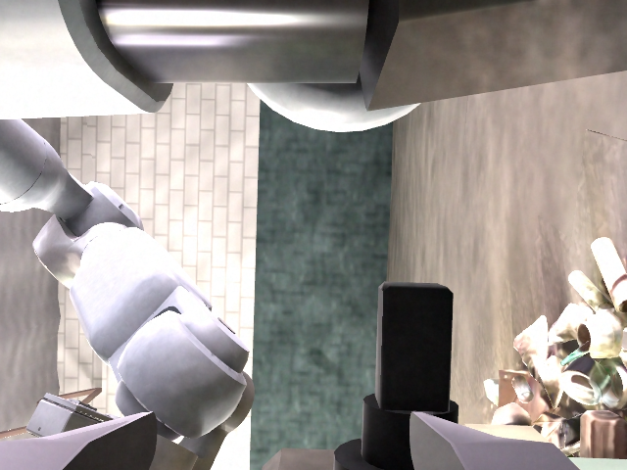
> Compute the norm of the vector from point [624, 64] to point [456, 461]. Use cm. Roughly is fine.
They're about 30 cm apart.
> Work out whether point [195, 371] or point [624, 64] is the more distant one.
Point [195, 371] is further away.
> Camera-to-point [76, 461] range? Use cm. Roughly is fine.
Roughly 7 cm.
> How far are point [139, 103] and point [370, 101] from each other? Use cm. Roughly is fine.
Roughly 11 cm.
